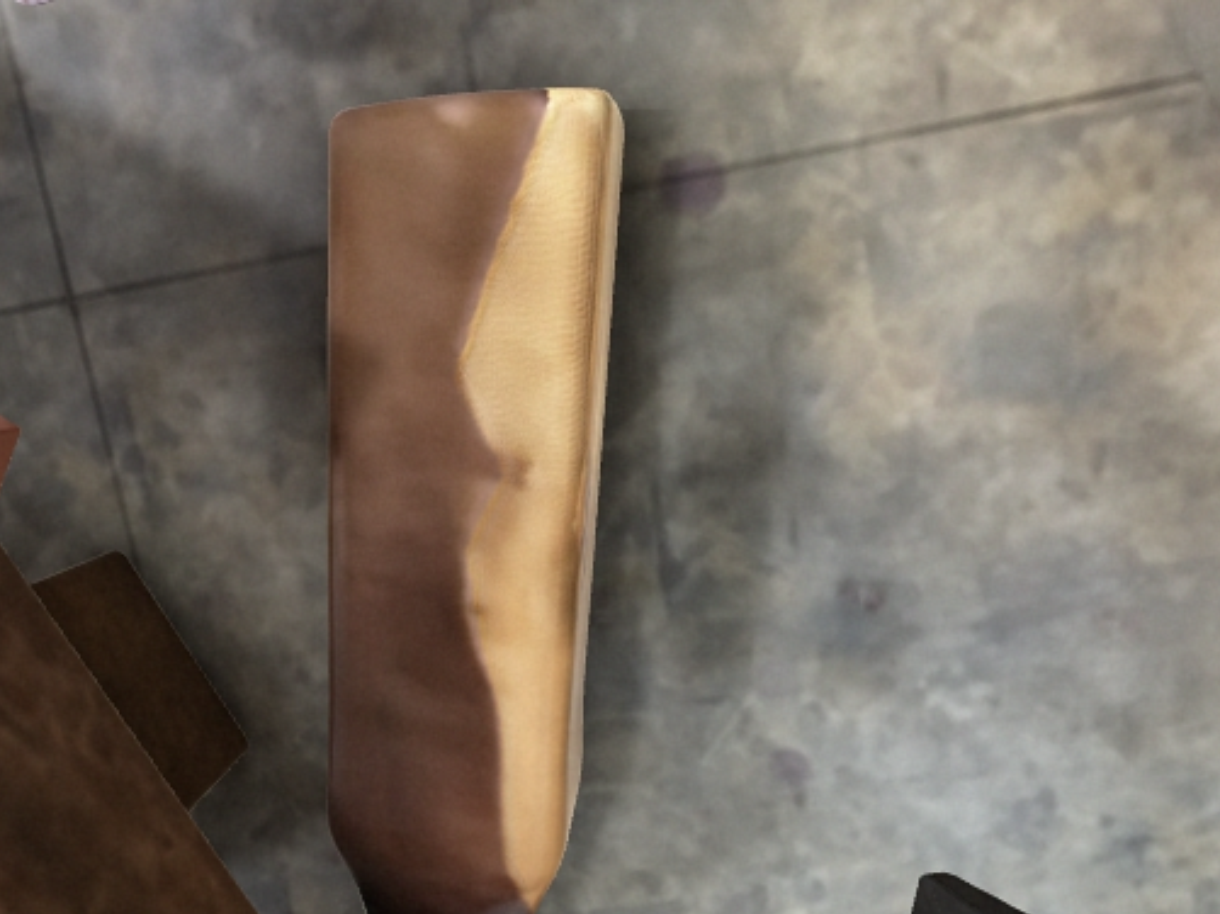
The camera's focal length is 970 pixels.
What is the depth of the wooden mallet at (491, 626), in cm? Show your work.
True span ≈ 6.5 cm
Edge pixels: (328, 626), (588, 627)
Apparent span = √((588 - 328)² + (627 - 626)²) = 260 px
Distance from the camera = focal length × true span / apparent span = 970 × 6.5 / 260 = 24.2 cm
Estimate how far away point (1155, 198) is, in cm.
23.7
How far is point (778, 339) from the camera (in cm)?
25.7
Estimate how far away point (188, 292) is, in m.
0.28
